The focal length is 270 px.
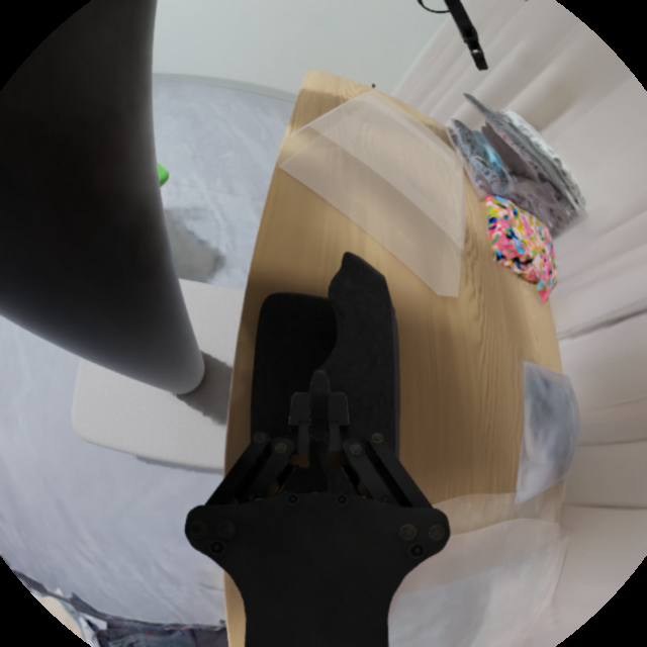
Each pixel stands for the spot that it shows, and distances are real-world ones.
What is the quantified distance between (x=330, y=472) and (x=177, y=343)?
0.715 feet

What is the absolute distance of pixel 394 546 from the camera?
65 millimetres

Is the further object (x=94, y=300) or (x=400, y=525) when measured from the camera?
(x=94, y=300)

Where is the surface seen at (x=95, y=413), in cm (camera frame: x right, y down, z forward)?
(-55.4, 22.0, 47.9)

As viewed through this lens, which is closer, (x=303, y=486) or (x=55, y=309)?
(x=55, y=309)

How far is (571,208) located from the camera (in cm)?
37.1

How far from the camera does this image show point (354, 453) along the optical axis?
0.316ft

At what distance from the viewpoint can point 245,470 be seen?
0.090m

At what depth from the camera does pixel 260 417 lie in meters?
0.191

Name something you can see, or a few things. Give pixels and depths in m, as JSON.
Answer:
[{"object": "clear plastic bag", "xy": [375, 181], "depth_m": 0.330}, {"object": "frosted bag", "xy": [559, 423], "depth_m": 0.290}, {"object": "bagged grey garment", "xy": [512, 137], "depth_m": 0.319}]

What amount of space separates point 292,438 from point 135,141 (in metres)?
0.133

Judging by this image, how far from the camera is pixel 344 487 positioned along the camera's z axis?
0.129m

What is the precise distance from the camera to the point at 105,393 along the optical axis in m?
0.505

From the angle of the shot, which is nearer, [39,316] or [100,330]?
[39,316]

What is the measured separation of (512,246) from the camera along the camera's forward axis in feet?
1.257

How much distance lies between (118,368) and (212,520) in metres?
0.200

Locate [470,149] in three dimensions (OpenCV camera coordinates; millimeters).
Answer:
(302, -358, 427)

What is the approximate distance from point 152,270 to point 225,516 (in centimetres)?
13.4
